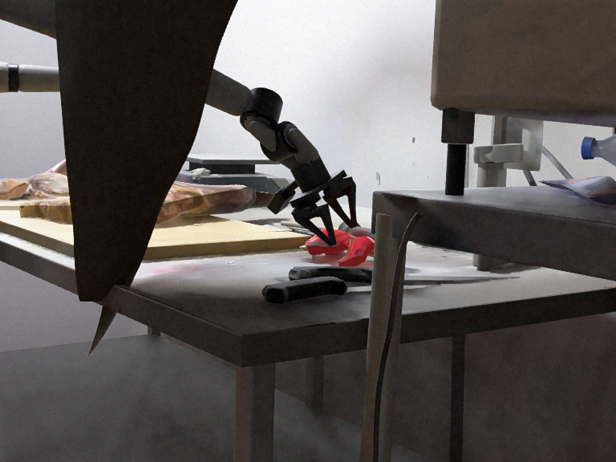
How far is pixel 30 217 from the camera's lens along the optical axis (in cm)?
192.0

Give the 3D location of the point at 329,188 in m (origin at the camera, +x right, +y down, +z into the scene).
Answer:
(0.036, -0.072, 1.620)

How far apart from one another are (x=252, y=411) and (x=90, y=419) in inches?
56.54

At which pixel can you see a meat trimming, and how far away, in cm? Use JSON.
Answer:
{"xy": [8, 185], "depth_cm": 224.1}

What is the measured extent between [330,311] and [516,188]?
295mm

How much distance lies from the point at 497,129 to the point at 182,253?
75.5 centimetres

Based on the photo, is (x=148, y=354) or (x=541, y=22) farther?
(x=148, y=354)

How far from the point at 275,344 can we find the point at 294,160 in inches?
22.14

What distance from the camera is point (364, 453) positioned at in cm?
113.9

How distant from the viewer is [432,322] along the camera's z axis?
1.265 m

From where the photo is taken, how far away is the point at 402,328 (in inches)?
48.61

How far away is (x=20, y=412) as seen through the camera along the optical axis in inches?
100.10

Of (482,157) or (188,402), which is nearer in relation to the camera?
(482,157)

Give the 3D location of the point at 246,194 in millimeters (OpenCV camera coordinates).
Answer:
(-135, -80, 2094)

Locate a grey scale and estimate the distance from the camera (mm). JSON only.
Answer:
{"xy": [218, 160], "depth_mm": 2735}

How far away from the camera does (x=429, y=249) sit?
1.841 m

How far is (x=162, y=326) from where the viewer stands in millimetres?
1251

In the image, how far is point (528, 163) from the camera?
1.977m

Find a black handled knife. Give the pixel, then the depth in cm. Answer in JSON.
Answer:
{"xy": [310, 289], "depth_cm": 130.6}

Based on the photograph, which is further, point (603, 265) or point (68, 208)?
point (68, 208)
